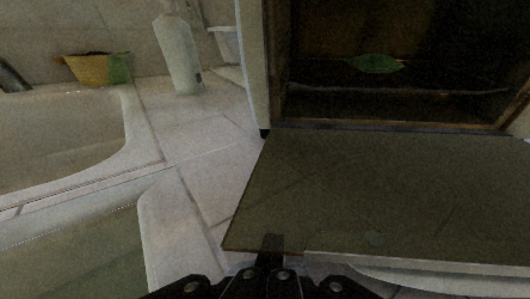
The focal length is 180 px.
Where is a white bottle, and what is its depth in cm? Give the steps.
Pixel: (186, 84)
Edge pixels: (164, 58), (194, 47)
Span in pixels = √((194 - 164)² + (58 - 47)²) = 32 px
True span ≈ 6.8 cm
Depth = focal length · true span / span in pixels = 180 · 6.8 / 32 = 38.2 cm
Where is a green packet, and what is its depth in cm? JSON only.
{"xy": [380, 65], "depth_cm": 22.5}
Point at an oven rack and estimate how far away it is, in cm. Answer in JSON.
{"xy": [495, 83], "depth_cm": 21.2}
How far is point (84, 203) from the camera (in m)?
0.157
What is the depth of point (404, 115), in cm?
23.5
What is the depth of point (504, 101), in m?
0.206
